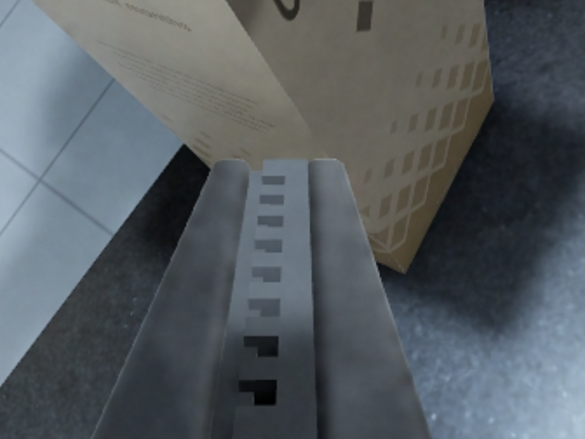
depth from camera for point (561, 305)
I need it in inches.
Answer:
That's 13.1 in.
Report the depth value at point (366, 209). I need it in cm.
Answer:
27.4 cm from the camera.
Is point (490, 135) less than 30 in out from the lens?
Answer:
yes
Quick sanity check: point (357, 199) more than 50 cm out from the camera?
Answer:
no
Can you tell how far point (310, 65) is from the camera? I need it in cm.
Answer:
19.2 cm or so.
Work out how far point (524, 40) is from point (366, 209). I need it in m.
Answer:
Around 0.167 m.
